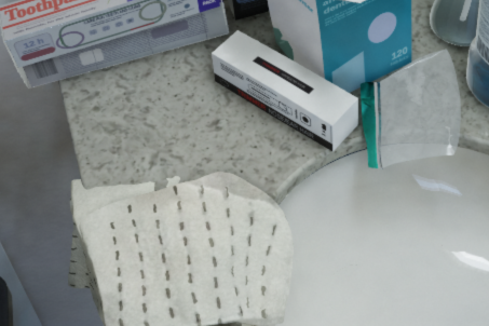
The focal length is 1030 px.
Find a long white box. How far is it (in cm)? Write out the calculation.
Pixel: (312, 106)
Opposite edges: (216, 48), (353, 129)
Apparent size = √((353 − 216)² + (129 − 48)²) = 159 px
Physical size ≈ 16.0 cm
Distance from the camera = focal length × physical size ÷ apparent size = 1030 × 16.0 ÷ 159 = 103.6 cm
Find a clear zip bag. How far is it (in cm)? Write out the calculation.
Pixel: (401, 123)
Opposite edges: (362, 119), (459, 100)
Apparent size = √((459 − 362)² + (119 − 100)²) = 99 px
Physical size ≈ 9.4 cm
Distance from the camera = focal length × physical size ÷ apparent size = 1030 × 9.4 ÷ 99 = 97.8 cm
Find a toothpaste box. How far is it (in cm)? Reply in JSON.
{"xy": [136, 11], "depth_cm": 104.3}
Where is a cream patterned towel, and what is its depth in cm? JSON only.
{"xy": [239, 231], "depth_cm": 94.4}
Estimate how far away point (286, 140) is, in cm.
101.0
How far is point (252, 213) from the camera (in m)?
0.953
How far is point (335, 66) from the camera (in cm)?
99.7
